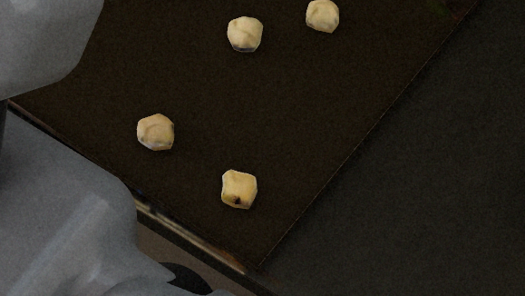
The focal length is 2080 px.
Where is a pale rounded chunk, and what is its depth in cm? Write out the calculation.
Pixel: (243, 40)
Edge pixels: (245, 16), (245, 51)
Apparent span = 51 - 16 = 35 px
Actual span ≈ 4.1 cm
Distance from the camera = focal length · actual span / apparent span = 2080 · 4.1 / 35 = 243.7 cm
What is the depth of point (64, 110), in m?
2.352
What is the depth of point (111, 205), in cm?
183.7
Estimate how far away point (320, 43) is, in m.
2.399
